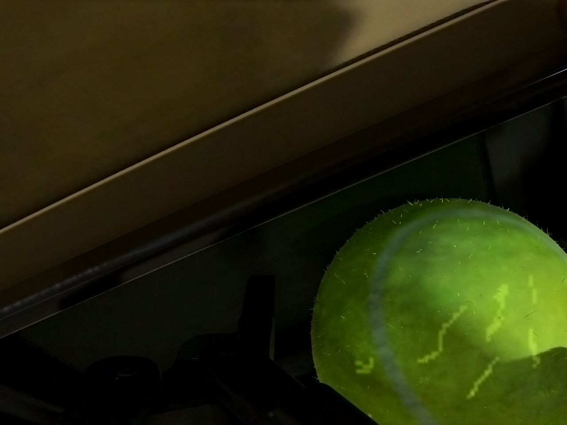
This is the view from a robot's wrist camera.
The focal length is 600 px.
The Euclidean distance from the gripper fingertips to the point at (30, 406) is 13.1 centimeters.
Measured from the fingertips, the point at (285, 320) is 4.4 centimeters away.
To line the gripper up with the point at (155, 355), it should move 7.9 centimeters to the left and 2.7 centimeters down.
The point at (155, 355) sits 18.8 centimeters from the camera.
